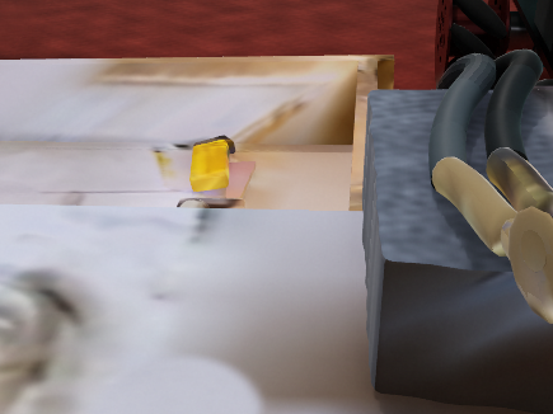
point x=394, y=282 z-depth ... 22.2 cm
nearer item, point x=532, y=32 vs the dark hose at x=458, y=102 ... the dark hose at x=458, y=102
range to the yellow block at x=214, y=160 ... 55.6 cm
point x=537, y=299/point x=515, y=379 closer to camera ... point x=537, y=299
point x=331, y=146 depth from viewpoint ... 60.7 cm
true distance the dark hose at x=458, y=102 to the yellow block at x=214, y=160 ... 30.4 cm
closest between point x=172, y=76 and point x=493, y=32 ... point x=172, y=76
